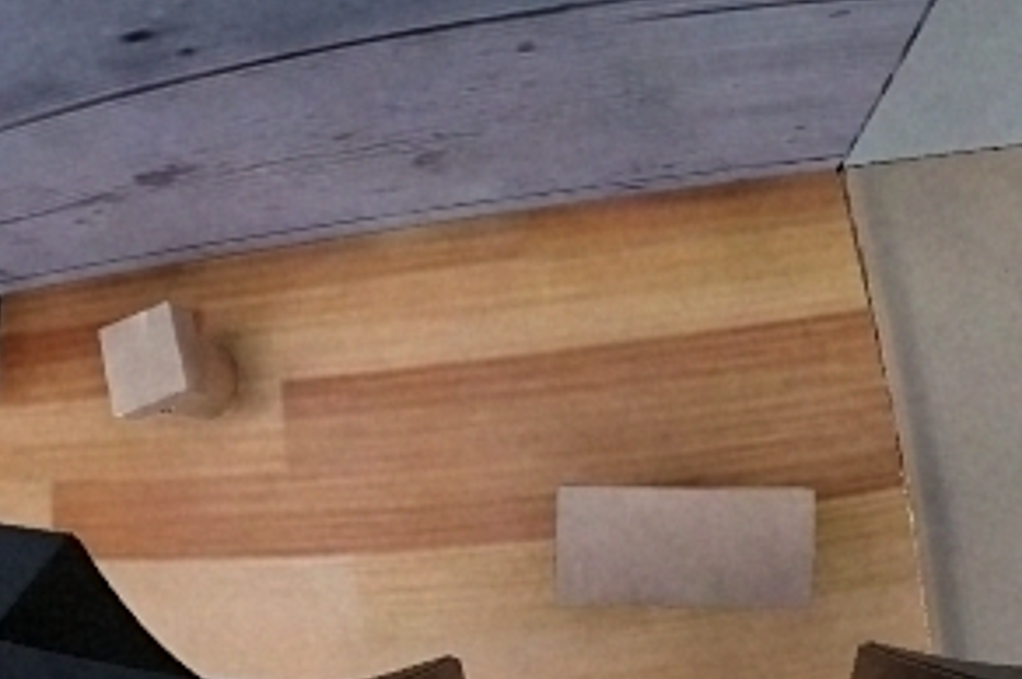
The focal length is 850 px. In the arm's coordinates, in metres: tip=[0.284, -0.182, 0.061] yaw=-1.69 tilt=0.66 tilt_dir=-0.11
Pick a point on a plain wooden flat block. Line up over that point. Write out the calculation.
Plain wooden flat block: at (694, 551)
Where the gripper would land: (655, 601)
Offset right in the image: about 0.009 m
Offset up in the image: about 0.021 m
Image right, in the arm's axes = (cos(yaw), sin(yaw)) = (cos(-1.69), sin(-1.69)) = (-0.119, -0.993)
Image up, in the arm's axes = (-sin(yaw), cos(yaw)) = (0.993, -0.119)
Move = offset right * image right + offset up * image up = 0.009 * (-0.119, -0.993) + 0.021 * (0.993, -0.119) = (0.020, -0.011) m
New position = tip + move = (0.284, -0.182) + (0.020, -0.011) = (0.304, -0.193) m
Distance to move = sqrt(0.020^2 + (-0.011)^2) = 0.023 m
Lined up already (within 0.02 m)? 0.023 >= 0.02, so no
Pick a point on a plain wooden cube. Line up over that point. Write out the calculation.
Plain wooden cube: at (159, 365)
Where the gripper would land: (655, 601)
Offset right in the image: about -0.144 m
Offset up in the image: about 0.068 m
Image right, in the arm's axes = (cos(yaw), sin(yaw)) = (cos(-1.69), sin(-1.69)) = (-0.119, -0.993)
Image up, in the arm's axes = (-sin(yaw), cos(yaw)) = (0.993, -0.119)
Move = offset right * image right + offset up * image up = -0.144 * (-0.119, -0.993) + 0.068 * (0.993, -0.119) = (0.085, 0.135) m
New position = tip + move = (0.284, -0.182) + (0.085, 0.135) = (0.369, -0.047) m
Distance to move = sqrt(0.085^2 + 0.135^2) = 0.160 m
Lined up already (within 0.02 m)? 0.160 >= 0.02, so no
